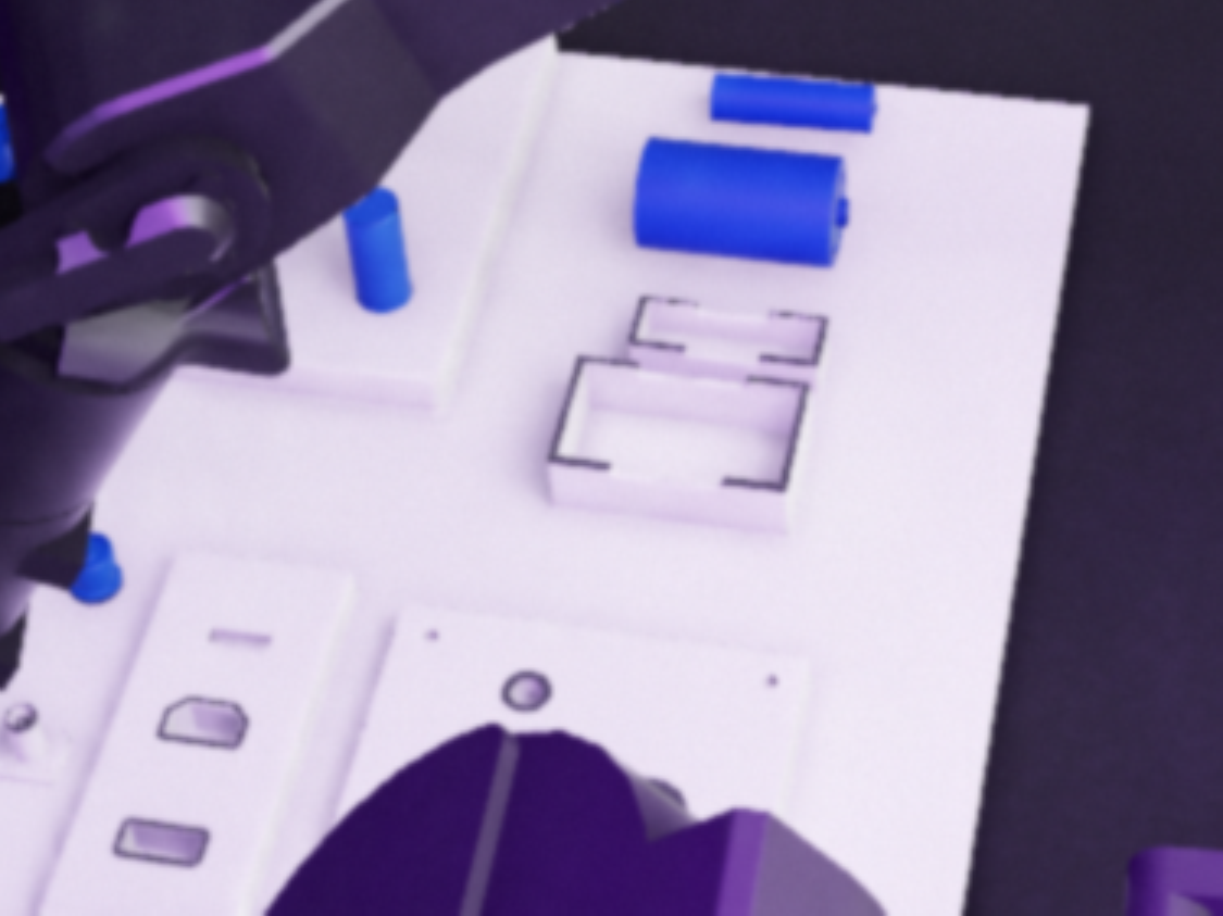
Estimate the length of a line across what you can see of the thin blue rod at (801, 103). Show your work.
Real size ≈ 5.0 cm
Edge pixels: (711, 96), (876, 109)
Size in the image = √((876 - 711)² + (109 - 96)²) = 166 px
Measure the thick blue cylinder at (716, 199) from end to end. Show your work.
Real size ≈ 6.1 cm
Edge pixels: (636, 192), (847, 213)
Size in the image = √((847 - 636)² + (213 - 192)²) = 212 px
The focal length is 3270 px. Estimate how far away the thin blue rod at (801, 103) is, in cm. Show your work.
Distance = focal length × real size / size in the image = 3270 × 5.0 / 166 = 98.5 cm
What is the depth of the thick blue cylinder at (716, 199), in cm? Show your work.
Distance = focal length × real size / size in the image = 3270 × 6.1 / 212 = 94.1 cm
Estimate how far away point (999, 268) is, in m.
0.954
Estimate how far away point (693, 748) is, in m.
0.829
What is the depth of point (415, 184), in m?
0.973
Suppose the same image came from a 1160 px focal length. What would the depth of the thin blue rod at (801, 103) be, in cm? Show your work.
Distance = focal length × real size / size in the image = 1160 × 5.0 / 166 = 34.9 cm
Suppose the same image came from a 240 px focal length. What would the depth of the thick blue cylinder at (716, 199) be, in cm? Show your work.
Distance = focal length × real size / size in the image = 240 × 6.1 / 212 = 6.9 cm
